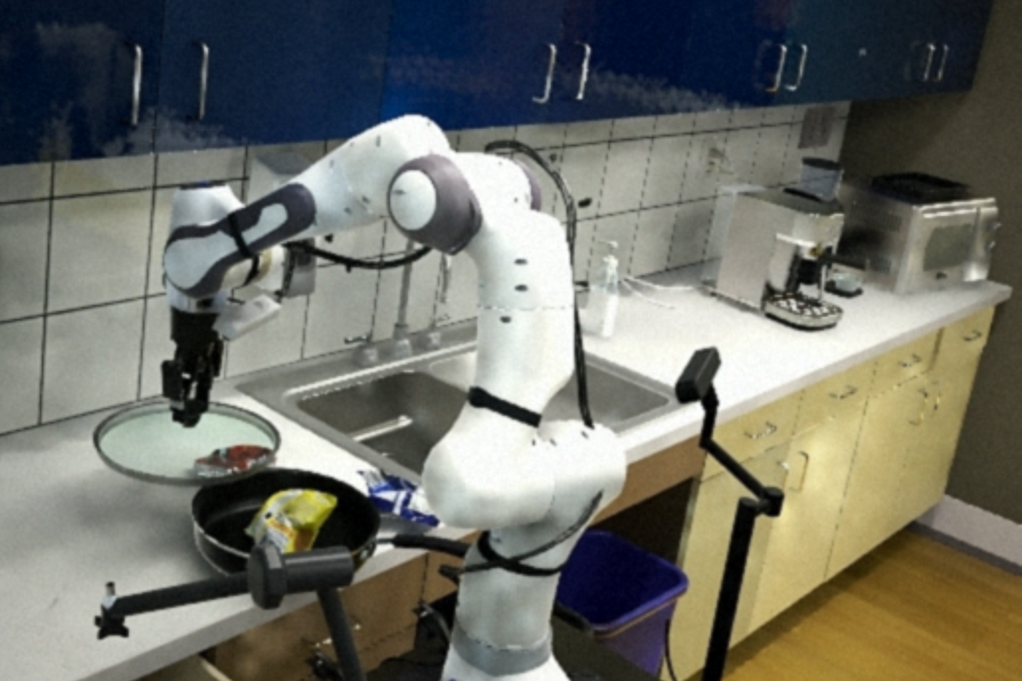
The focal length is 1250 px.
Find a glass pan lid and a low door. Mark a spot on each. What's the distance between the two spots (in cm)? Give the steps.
Glass pan lid: at (218, 446), depth: about 180.0 cm
Low door: at (781, 573), depth: about 321.9 cm
Difference across the image: about 138.3 cm
Depth difference = 321.9 - 180.0 = 141.9 cm
Distance = sqrt(difference across the image^2 + depth difference^2) = sqrt(138.3^2 + 141.9^2) = 198.1 cm
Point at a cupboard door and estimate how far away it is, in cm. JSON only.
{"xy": [811, 66], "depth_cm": 304.7}
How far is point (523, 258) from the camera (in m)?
1.380
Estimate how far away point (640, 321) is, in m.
3.101
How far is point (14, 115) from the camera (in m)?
1.525
